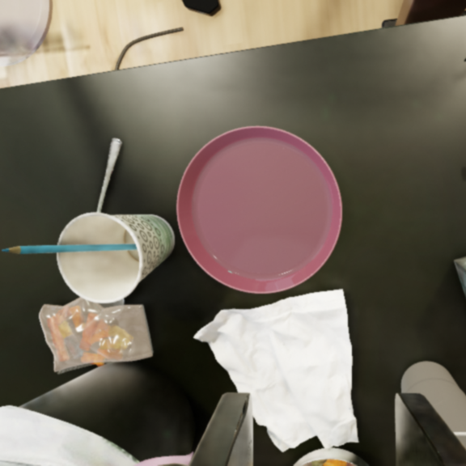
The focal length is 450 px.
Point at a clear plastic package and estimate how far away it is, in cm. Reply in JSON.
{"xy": [88, 335], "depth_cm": 54.9}
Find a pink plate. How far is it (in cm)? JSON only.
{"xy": [244, 216], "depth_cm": 52.2}
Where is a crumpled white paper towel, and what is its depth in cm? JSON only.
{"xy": [281, 371], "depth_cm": 54.5}
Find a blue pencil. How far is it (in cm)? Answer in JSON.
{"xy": [94, 247], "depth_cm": 45.6}
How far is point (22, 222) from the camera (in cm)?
56.3
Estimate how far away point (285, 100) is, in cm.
50.1
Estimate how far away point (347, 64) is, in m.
0.487
